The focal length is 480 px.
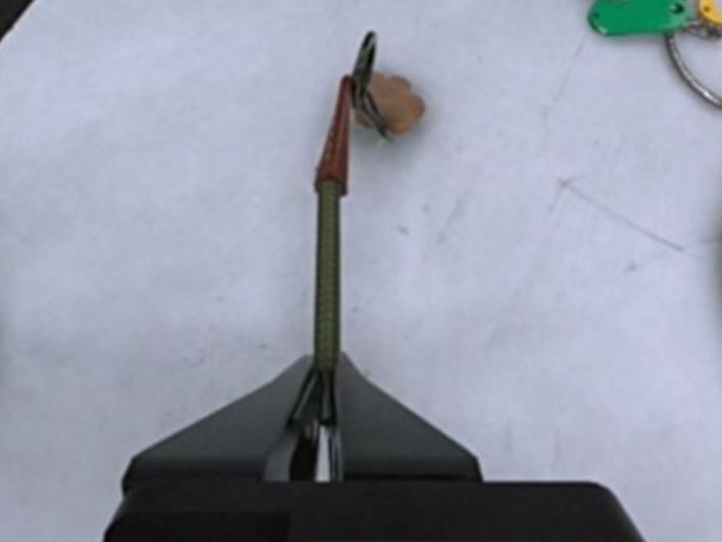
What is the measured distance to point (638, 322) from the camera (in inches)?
8.76

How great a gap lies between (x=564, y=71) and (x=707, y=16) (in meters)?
0.082

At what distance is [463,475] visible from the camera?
0.245 ft

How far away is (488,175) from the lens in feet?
0.739

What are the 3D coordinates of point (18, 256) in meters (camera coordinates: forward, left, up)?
(0.210, 0.152, 0.008)

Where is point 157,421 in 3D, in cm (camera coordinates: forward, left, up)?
(20.8, 8.5, -6.0)

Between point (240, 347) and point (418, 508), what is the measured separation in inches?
6.13

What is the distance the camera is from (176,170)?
8.55 inches

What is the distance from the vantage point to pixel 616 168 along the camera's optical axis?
229 mm

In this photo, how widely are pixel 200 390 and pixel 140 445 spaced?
3.1cm

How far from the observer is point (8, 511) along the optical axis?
202mm

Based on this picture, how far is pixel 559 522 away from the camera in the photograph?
6.7cm

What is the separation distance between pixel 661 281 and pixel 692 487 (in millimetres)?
85

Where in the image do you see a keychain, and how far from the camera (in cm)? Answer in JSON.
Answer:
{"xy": [383, 109], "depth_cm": 20.0}

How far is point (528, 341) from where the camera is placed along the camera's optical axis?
0.219 m

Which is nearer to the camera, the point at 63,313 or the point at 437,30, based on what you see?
the point at 63,313
